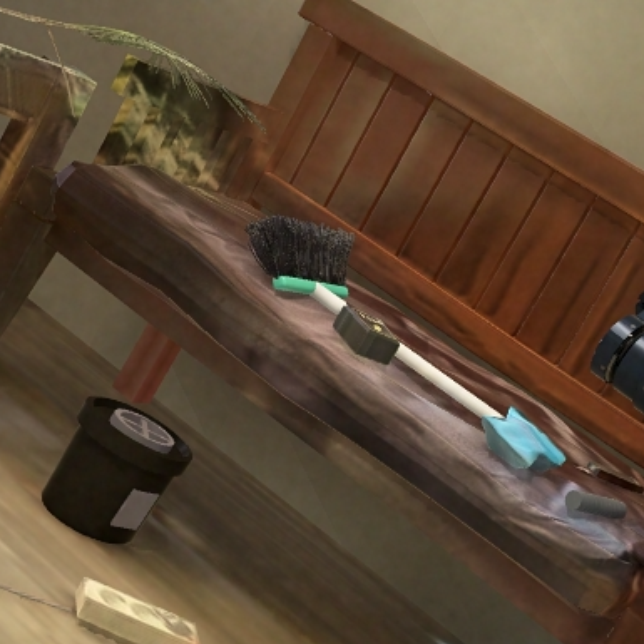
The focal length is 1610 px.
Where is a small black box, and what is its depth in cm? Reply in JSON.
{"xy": [352, 327], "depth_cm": 225.4}
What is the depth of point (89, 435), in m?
2.304
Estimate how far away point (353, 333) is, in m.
2.243
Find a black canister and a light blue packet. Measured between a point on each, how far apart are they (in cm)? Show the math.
Black canister: pixel (111, 439), depth ≈ 227.5 cm
Light blue packet: pixel (541, 457), depth ≈ 212.1 cm
Difference across the image ≈ 58.3 cm
Depth difference = 227.5 − 212.1 = 15.4 cm
Total distance = √(difference across the image² + depth difference²) = √(58.3² + 15.4²) = 60.3 cm
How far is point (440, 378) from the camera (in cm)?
228.7
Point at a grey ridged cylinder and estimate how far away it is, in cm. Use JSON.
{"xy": [574, 497], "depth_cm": 203.9}
